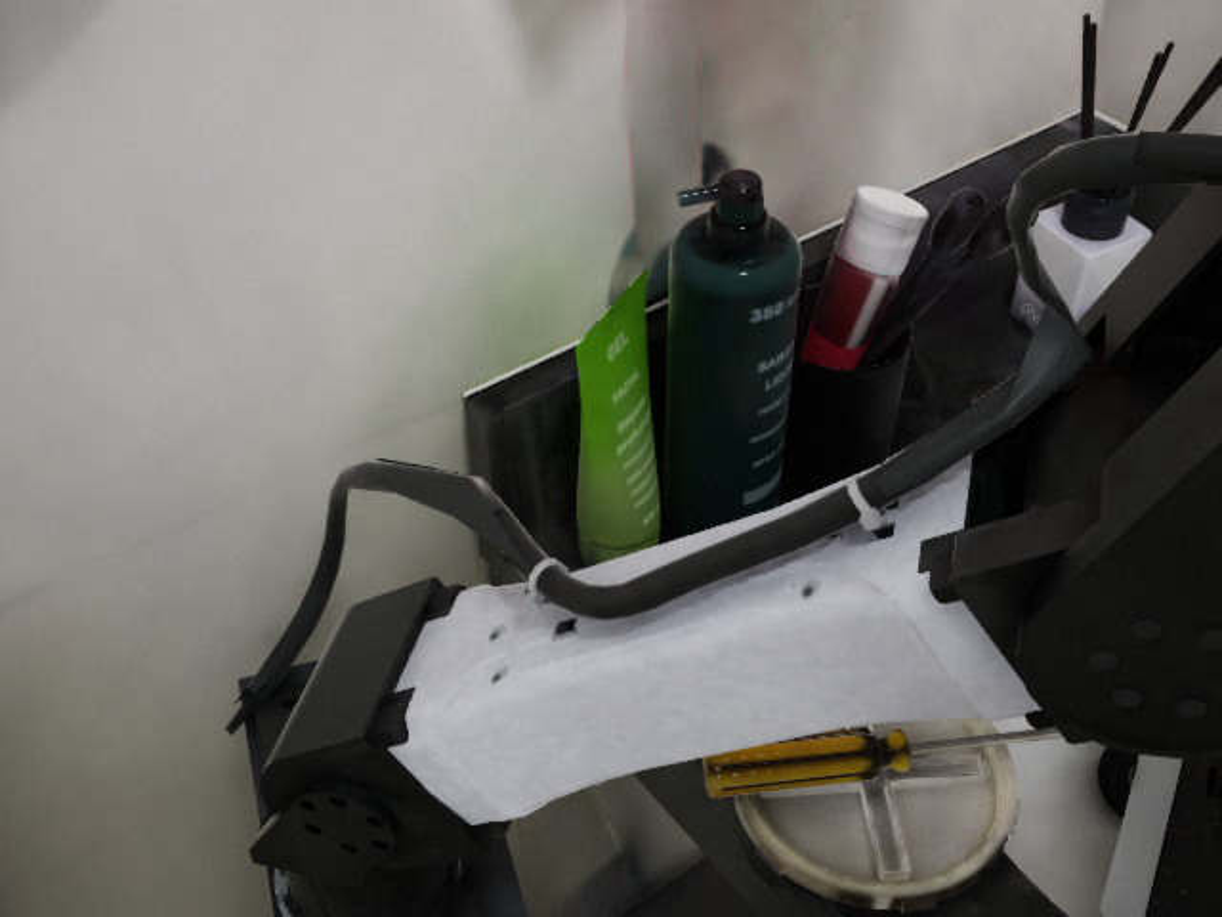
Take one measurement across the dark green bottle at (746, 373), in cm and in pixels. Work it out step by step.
Actual span ≈ 5.5 cm
Opposite edges: (666, 372), (790, 375)
Span in pixels = √((790 - 666)² + (375 - 372)²) = 124 px
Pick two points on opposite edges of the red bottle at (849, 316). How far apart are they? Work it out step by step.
Actual span ≈ 3.1 cm
Opposite edges: (815, 304), (876, 326)
Span in pixels = √((876 - 815)² + (326 - 304)²) = 65 px
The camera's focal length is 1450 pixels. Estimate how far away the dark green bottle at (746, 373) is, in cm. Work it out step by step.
Distance from the camera = focal length × actual span / span in pixels = 1450 × 5.5 / 124 = 64.3 cm
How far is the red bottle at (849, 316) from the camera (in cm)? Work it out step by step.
Distance from the camera = focal length × actual span / span in pixels = 1450 × 3.1 / 65 = 69.2 cm
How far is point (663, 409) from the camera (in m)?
0.720
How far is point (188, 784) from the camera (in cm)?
69.7
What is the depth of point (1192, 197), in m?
0.329
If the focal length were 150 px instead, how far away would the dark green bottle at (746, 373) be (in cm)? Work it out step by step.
Distance from the camera = focal length × actual span / span in pixels = 150 × 5.5 / 124 = 6.7 cm
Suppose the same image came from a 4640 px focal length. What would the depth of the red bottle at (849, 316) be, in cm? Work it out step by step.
Distance from the camera = focal length × actual span / span in pixels = 4640 × 3.1 / 65 = 221.3 cm
